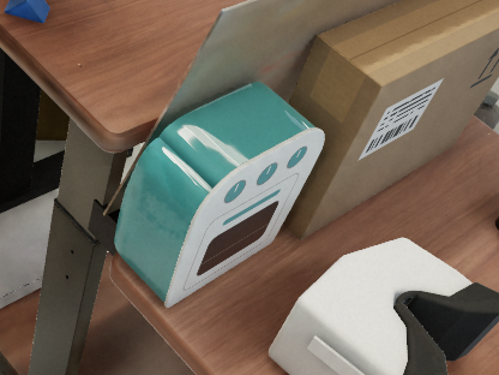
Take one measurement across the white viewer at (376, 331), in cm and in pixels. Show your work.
Actual span ~ 13.7 cm
Edge pixels: (306, 291), (447, 373)
Span in the image = sqrt((447 - 306)**2 + (373 - 291)**2) = 163 px
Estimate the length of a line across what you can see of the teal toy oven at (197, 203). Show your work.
Actual span ~ 21.8 cm
Edge pixels: (129, 265), (298, 113)
Span in the image = sqrt((298 - 129)**2 + (265 - 113)**2) = 227 px
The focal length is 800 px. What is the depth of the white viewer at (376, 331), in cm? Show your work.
Distance from the camera = focal length * actual span / span in the image = 800 * 13.7 / 163 = 67.2 cm
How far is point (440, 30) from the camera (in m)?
0.794
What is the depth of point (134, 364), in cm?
138.9
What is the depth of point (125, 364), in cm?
138.5
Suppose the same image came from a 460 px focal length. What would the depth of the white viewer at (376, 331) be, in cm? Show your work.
Distance from the camera = focal length * actual span / span in the image = 460 * 13.7 / 163 = 38.7 cm
